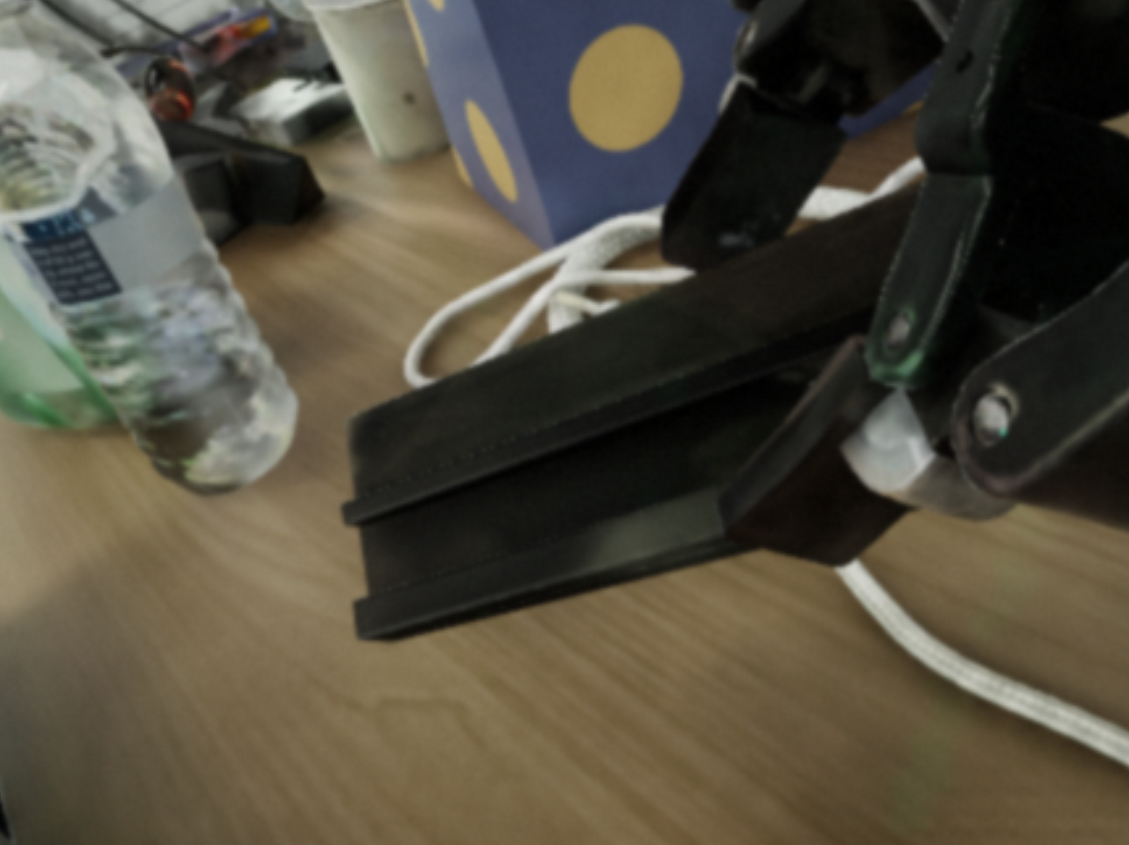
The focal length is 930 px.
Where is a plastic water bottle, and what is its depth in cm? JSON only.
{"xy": [30, 124], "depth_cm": 29.1}
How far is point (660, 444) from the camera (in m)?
0.169
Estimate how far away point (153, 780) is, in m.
0.269
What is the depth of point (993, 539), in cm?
24.3
